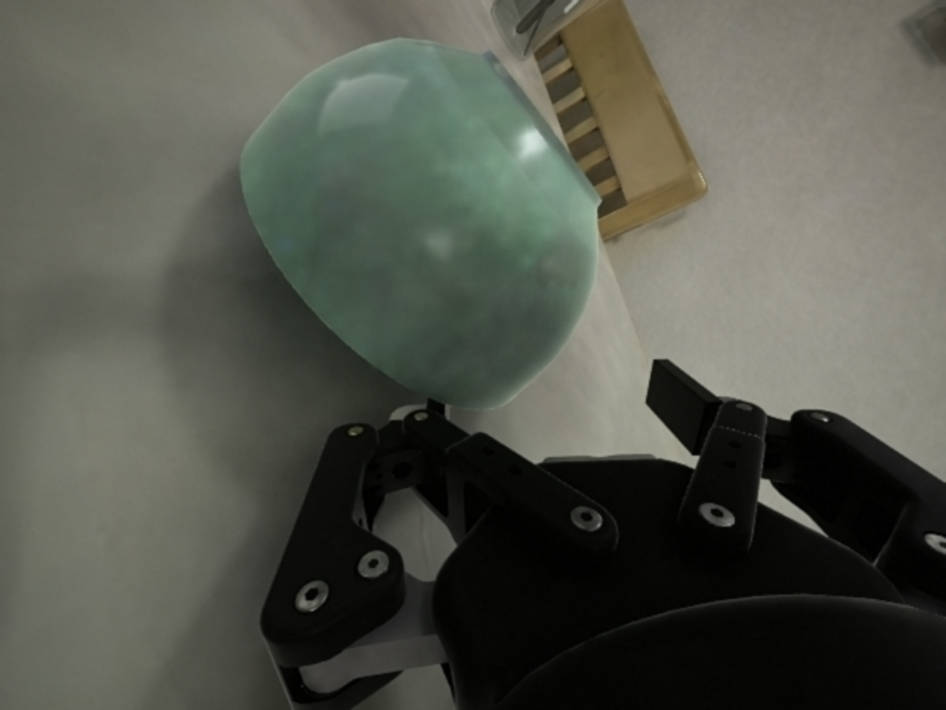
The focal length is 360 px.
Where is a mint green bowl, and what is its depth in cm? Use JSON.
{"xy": [469, 204], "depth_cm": 9.2}
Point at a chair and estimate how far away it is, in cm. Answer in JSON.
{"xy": [651, 144], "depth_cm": 56.2}
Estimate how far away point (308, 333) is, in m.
0.14
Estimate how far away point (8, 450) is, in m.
0.08
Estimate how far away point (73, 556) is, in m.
0.08
